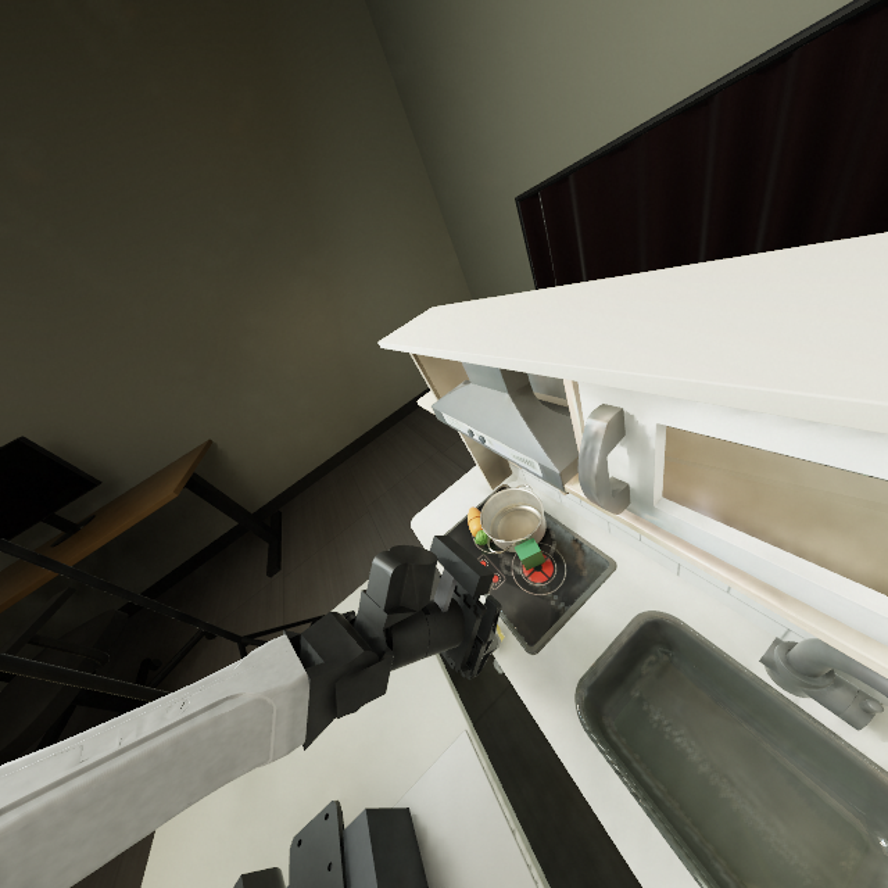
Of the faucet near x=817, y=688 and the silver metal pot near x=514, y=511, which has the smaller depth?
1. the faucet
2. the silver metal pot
1
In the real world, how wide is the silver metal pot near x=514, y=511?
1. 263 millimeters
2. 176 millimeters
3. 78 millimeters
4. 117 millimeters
4
